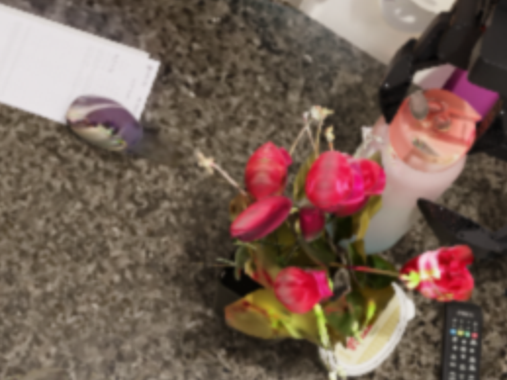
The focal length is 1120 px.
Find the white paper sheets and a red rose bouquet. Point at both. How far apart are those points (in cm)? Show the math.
White paper sheets: pixel (55, 55), depth ≈ 138.9 cm
Red rose bouquet: pixel (296, 279), depth ≈ 102.8 cm
Difference in the image plane ≈ 37.5 cm
Depth difference = 138.9 - 102.8 = 36.1 cm
Total distance = √(difference in the image plane² + depth difference²) = √(37.5² + 36.1²) = 52.1 cm
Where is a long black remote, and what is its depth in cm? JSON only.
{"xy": [453, 351], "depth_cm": 130.3}
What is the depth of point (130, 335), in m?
1.294
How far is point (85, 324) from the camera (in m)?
1.294
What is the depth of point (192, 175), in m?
1.362
